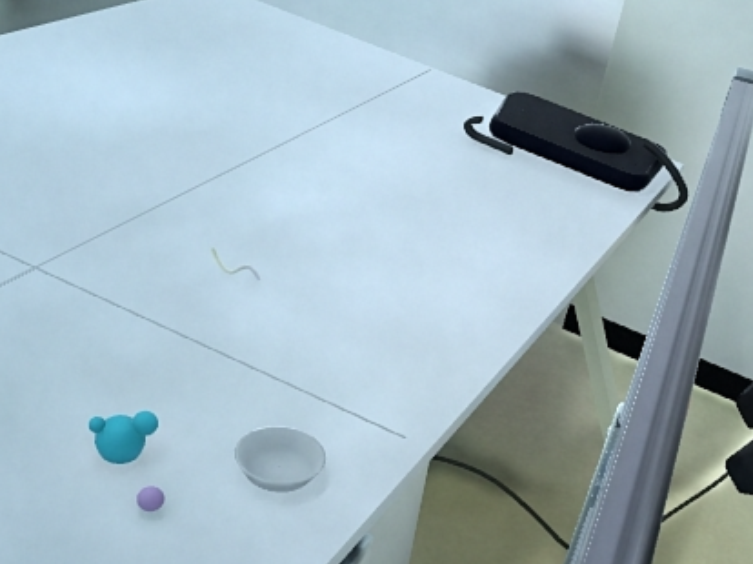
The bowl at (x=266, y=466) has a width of 10 cm.
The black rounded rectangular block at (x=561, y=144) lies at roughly 202 cm from the camera.
